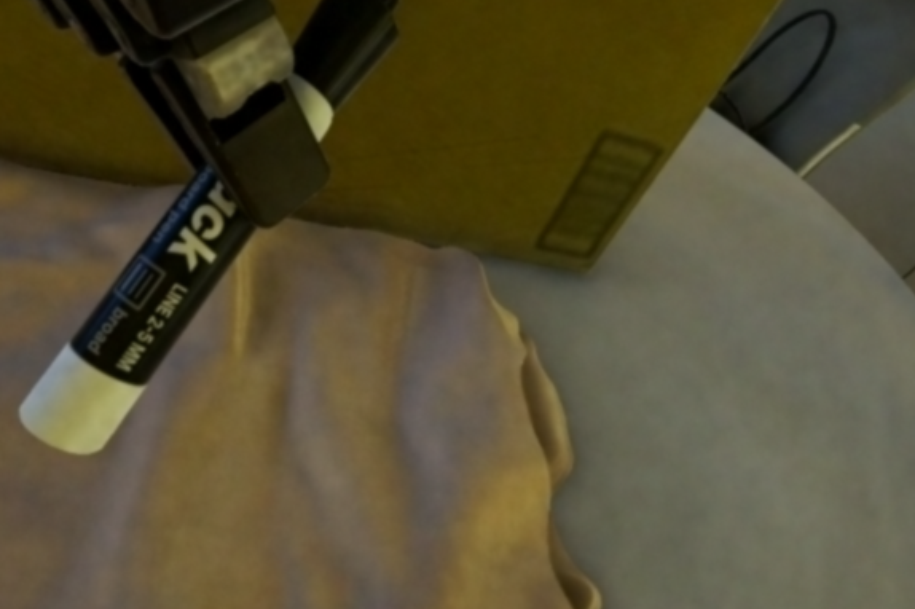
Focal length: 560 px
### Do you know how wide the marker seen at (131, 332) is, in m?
about 0.017 metres

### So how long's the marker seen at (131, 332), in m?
about 0.061 metres

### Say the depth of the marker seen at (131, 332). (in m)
about 0.113 metres

